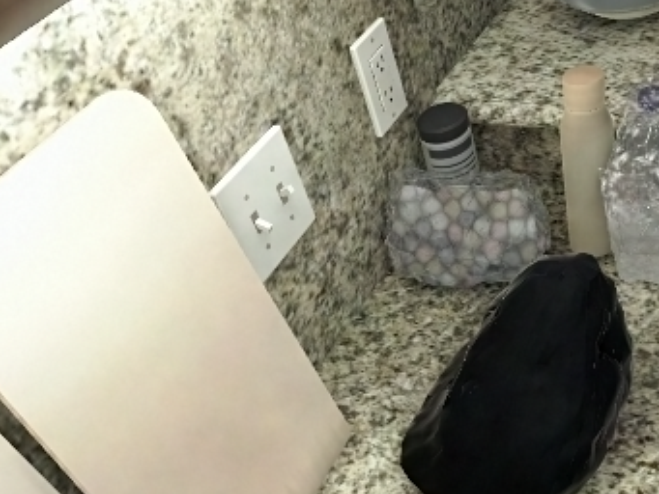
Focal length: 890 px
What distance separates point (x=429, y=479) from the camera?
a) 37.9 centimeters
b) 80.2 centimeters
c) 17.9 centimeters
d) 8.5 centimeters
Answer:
b)
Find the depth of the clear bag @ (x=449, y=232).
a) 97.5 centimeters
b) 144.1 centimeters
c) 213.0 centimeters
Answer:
a)
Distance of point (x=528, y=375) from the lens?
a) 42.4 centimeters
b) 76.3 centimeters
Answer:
b)
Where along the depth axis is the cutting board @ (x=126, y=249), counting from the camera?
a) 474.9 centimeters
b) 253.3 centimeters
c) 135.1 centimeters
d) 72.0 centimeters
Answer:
d)
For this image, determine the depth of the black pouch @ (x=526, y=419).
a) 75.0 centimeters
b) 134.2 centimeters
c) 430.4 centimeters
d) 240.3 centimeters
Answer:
a)
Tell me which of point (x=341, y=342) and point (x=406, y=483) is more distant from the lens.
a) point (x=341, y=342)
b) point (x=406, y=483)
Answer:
a)
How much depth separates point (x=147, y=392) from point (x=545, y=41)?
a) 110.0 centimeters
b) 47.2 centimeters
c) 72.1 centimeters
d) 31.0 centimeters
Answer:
b)
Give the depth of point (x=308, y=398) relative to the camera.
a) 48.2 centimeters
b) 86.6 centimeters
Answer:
b)
